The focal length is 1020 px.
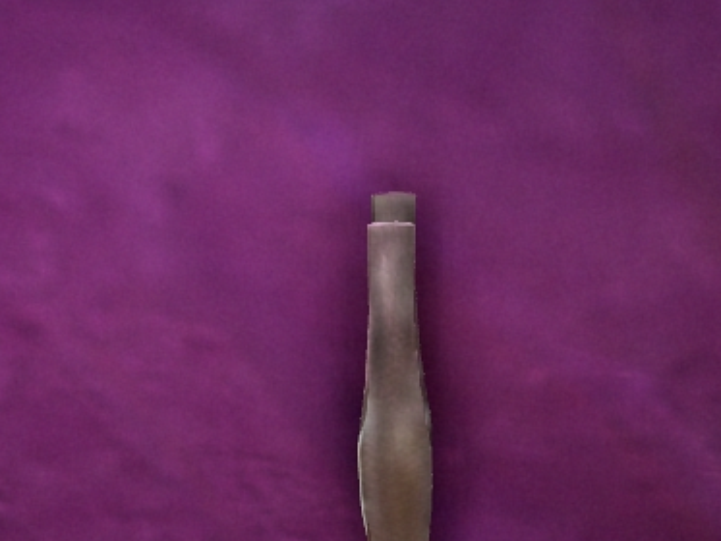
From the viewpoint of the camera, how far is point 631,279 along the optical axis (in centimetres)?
11.6

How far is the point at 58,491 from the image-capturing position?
0.448 ft

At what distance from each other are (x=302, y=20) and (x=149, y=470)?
62 mm

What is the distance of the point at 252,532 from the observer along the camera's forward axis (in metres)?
0.137

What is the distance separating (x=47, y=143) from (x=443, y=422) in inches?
2.24

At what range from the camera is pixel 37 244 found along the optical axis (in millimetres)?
120

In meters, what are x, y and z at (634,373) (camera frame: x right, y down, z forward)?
(0.033, 0.013, 0.122)

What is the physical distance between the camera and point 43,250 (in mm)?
121

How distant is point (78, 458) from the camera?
13.4cm

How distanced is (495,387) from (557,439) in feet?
0.036

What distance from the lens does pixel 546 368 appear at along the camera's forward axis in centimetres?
12.2

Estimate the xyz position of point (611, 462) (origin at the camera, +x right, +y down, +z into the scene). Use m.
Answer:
(0.032, 0.024, 0.128)

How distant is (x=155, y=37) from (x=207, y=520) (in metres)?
0.064

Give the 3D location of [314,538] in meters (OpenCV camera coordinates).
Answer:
(-0.006, 0.036, 0.137)

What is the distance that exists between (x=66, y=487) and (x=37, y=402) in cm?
1.4

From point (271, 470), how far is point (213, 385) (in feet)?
0.047

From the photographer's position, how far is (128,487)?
0.444 feet

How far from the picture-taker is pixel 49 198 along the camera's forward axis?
0.117 meters
